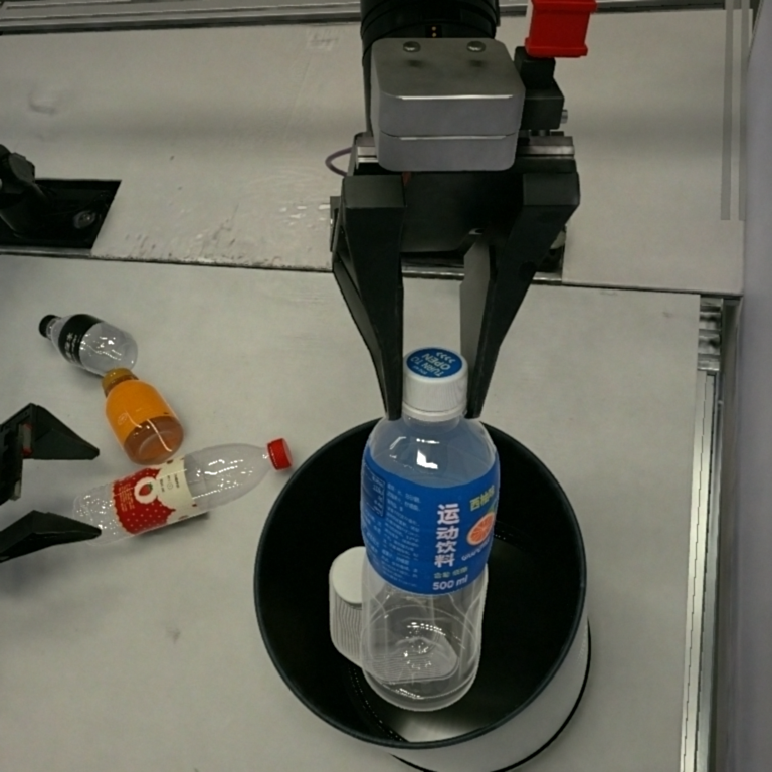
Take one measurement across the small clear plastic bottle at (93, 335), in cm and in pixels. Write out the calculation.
Actual span ≈ 6.1 cm
Opposite edges: (81, 367), (100, 318)
Span in the image = sqrt((100 - 81)^2 + (367 - 318)^2) = 53 px
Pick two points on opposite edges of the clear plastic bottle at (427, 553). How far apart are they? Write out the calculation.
Actual span ≈ 6.3 cm
Opposite edges: (363, 553), (488, 554)
Span in the image = sqrt((488 - 363)^2 + (554 - 553)^2) = 125 px
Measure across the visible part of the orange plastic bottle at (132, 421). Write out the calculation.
Actual span ≈ 6.3 cm
Opposite edges: (114, 434), (164, 401)
Span in the image = sqrt((164 - 114)^2 + (434 - 401)^2) = 60 px
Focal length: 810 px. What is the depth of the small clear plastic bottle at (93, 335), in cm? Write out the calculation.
Distance from the camera = focal length * actual span / span in the image = 810 * 6.1 / 53 = 93.2 cm
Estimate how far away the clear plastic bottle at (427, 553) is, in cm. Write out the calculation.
Distance from the camera = focal length * actual span / span in the image = 810 * 6.3 / 125 = 40.8 cm
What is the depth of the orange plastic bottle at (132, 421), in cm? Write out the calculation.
Distance from the camera = focal length * actual span / span in the image = 810 * 6.3 / 60 = 85.0 cm
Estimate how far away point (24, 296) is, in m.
1.06
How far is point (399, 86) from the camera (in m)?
0.23
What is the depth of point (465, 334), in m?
0.37
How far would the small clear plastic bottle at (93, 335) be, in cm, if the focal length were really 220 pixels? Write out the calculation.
Distance from the camera = focal length * actual span / span in the image = 220 * 6.1 / 53 = 25.3 cm
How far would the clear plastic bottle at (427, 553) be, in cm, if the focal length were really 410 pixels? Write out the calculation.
Distance from the camera = focal length * actual span / span in the image = 410 * 6.3 / 125 = 20.7 cm
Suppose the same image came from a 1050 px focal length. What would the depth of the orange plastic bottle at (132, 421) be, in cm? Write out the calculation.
Distance from the camera = focal length * actual span / span in the image = 1050 * 6.3 / 60 = 110.2 cm
